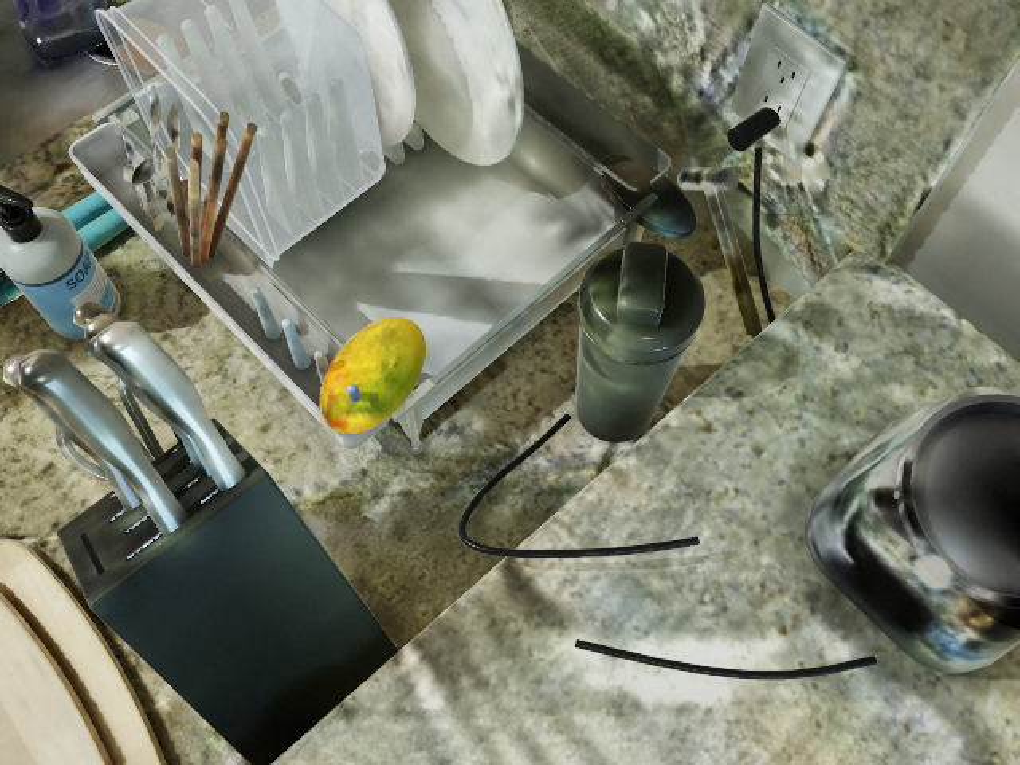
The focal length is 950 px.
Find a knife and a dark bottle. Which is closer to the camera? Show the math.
Knife: at (176, 407), depth ≈ 55.5 cm
Dark bottle: at (628, 378), depth ≈ 70.8 cm
Comparison: 55.5 < 70.8
Closer to the camera: knife
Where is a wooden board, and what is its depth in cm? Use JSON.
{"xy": [34, 596], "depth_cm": 75.9}
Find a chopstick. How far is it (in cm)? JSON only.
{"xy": [233, 190], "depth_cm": 71.7}
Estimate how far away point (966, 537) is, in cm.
57.4
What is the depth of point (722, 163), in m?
0.864
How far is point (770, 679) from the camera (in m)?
0.640
